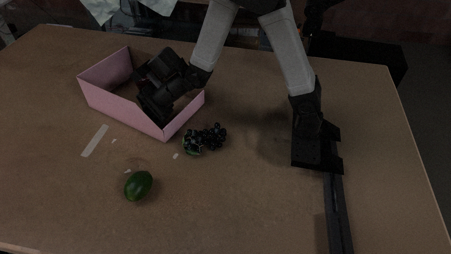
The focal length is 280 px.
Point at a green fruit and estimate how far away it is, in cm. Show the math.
Pixel: (134, 186)
Opposite edges: (123, 193), (152, 178)
Size in pixels = √((152 − 123)² + (193 − 178)²) = 33 px
Physical size ≈ 7.2 cm
Depth = focal length × physical size ÷ size in pixels = 280 × 7.2 ÷ 33 = 61.1 cm
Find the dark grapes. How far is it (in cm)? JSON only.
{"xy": [194, 135], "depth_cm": 75.6}
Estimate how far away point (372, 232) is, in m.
0.64
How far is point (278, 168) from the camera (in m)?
0.76
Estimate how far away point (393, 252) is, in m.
0.61
